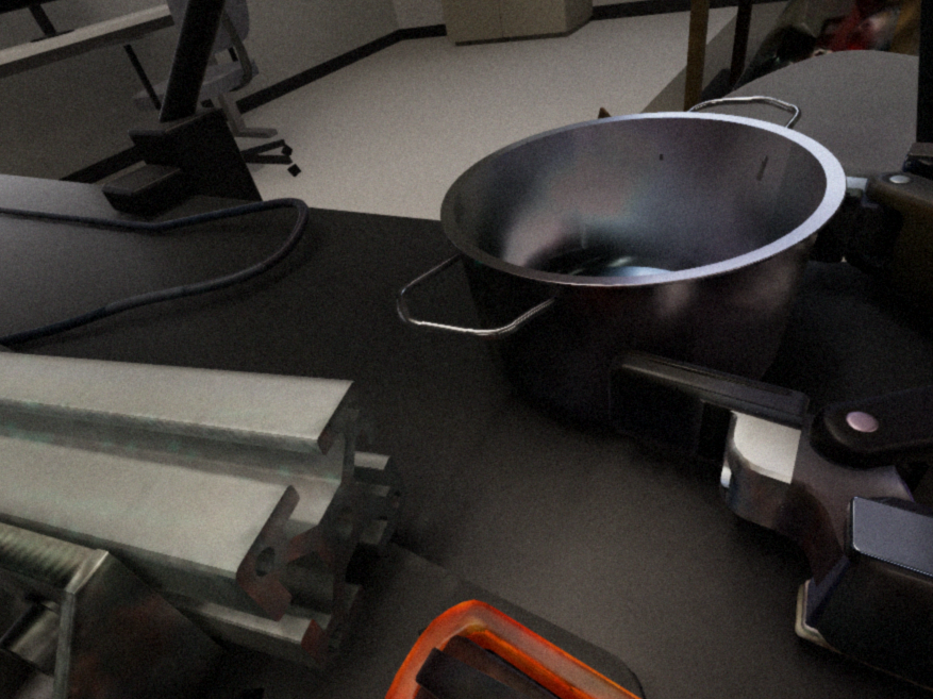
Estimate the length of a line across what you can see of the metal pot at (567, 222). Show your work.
True span ~ 9.5 cm
Edge pixels: (475, 163), (789, 315)
Apparent span = sqrt((789 - 475)**2 + (315 - 163)**2) = 349 px
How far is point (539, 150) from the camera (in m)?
0.170
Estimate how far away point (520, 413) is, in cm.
15.3
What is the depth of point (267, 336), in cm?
21.2
